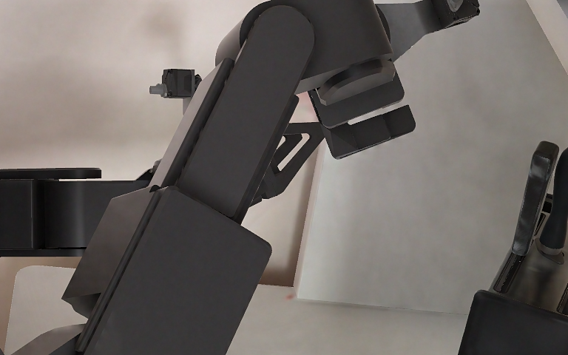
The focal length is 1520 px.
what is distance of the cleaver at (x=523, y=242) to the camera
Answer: From the lens, the cleaver at (x=523, y=242) is about 128.4 cm away.
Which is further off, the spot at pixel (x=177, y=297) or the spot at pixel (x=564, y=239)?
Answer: Of the spot at pixel (x=177, y=297) and the spot at pixel (x=564, y=239), the camera is farther from the spot at pixel (x=564, y=239).
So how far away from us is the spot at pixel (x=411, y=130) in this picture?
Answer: The distance between the lens and the spot at pixel (x=411, y=130) is 114.8 cm.
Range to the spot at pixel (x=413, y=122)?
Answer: The camera is separated from the spot at pixel (x=413, y=122) by 114.9 cm.
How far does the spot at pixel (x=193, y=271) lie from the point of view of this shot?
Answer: The camera is separated from the spot at pixel (x=193, y=271) by 91.2 cm.
